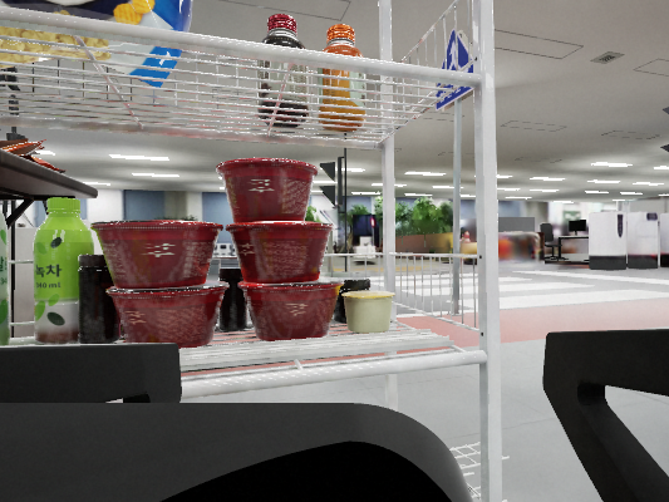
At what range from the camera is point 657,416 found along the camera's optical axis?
41.95 inches

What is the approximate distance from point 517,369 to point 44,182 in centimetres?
171.8

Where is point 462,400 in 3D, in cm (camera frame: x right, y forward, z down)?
(39.7, 121.8, 46.4)

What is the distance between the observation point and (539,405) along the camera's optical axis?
1160 mm

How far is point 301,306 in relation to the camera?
1.420 ft

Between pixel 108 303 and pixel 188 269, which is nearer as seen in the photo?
pixel 188 269

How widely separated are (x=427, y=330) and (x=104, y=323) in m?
0.357

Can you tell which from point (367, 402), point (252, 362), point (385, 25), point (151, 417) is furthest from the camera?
point (367, 402)

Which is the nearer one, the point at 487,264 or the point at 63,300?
the point at 487,264

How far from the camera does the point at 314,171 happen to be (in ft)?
1.492

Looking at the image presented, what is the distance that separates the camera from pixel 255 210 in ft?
1.409

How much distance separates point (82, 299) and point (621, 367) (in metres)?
0.501

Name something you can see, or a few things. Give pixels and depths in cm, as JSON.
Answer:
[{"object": "noodle bowl", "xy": [274, 303], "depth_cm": 43.1}, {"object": "snack rack", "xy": [482, 122], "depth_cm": 37.5}, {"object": "white metal rack", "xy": [367, 340], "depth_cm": 41.4}]

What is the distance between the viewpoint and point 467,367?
1.556m

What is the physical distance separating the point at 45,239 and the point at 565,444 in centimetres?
109.9

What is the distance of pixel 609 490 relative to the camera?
0.070 m

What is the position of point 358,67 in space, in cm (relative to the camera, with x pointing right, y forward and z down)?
(2.1, 34.5, -15.9)

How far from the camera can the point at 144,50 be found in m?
0.417
